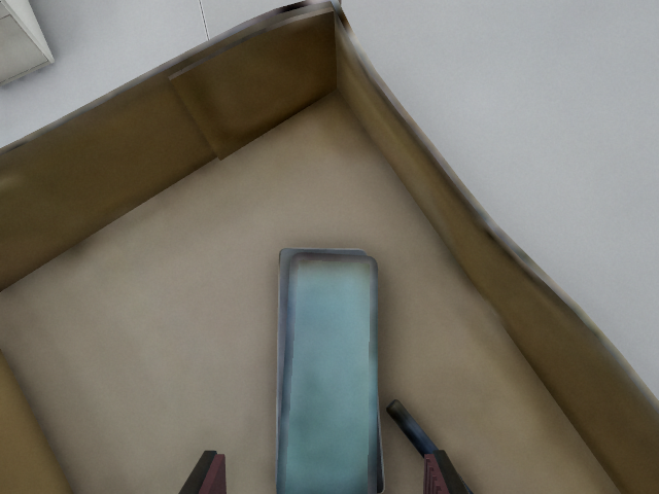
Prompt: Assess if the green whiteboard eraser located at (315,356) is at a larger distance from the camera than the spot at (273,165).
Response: Nope.

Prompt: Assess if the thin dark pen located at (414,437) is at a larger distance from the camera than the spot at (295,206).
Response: Nope.

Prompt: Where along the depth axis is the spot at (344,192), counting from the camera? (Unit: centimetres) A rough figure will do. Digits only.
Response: 22

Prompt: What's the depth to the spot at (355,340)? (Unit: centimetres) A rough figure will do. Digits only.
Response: 17

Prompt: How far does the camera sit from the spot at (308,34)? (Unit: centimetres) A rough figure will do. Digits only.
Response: 18

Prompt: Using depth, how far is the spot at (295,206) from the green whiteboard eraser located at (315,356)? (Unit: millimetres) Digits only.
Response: 84

